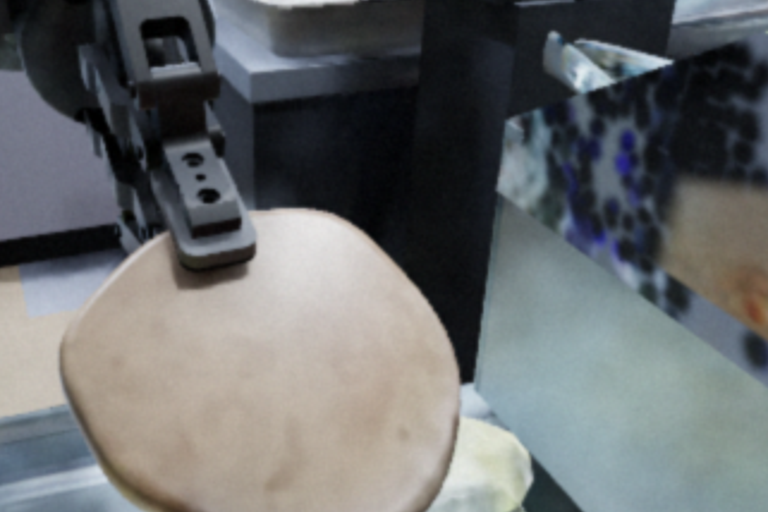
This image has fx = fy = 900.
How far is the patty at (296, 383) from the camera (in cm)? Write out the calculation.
Physical size ~ 10.0 cm
Opposite edges: (84, 437), (452, 345)
Apparent size = sqrt((452 - 84)**2 + (437 - 345)**2) = 379 px
Depth = focal length * physical size / apparent size = 900 * 10.0 / 379 = 23.7 cm
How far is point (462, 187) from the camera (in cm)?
76.0
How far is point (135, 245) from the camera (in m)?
0.319
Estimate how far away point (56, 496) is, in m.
0.398
